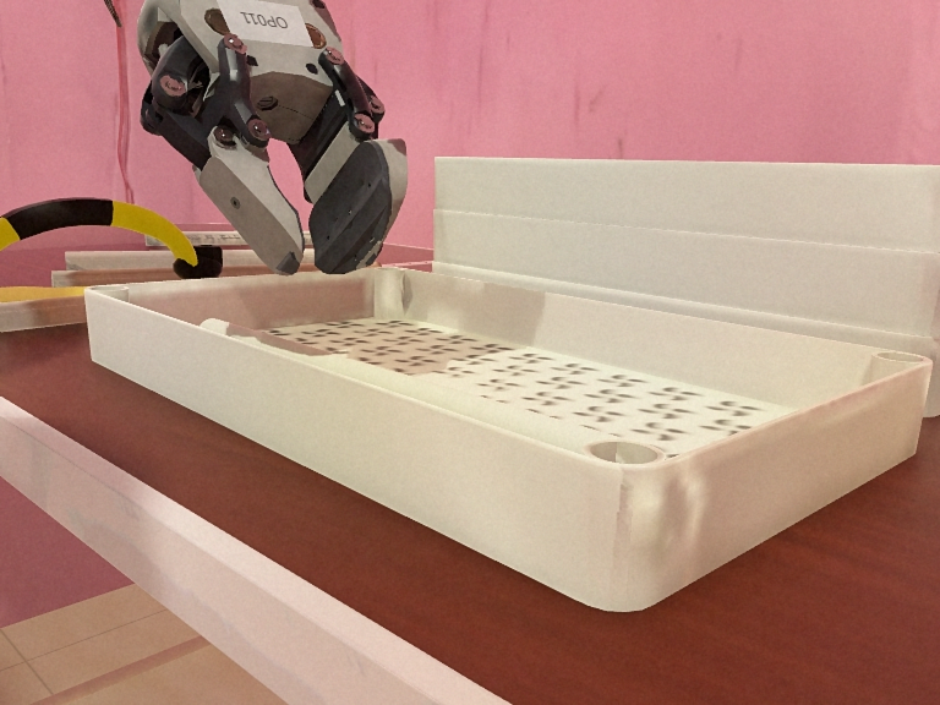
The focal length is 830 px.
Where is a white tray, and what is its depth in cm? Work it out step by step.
Position in the image: (786, 208)
Opposite edges: (686, 231), (688, 161)
Apparent size = sqrt((688 - 686)^2 + (231 - 161)^2) = 70 px
Physical size ≈ 3.3 cm
Distance from the camera = focal length * physical size / apparent size = 830 * 3.3 / 70 = 39.1 cm
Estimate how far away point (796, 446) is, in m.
0.22
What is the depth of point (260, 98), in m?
0.32
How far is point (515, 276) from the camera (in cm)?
48.5
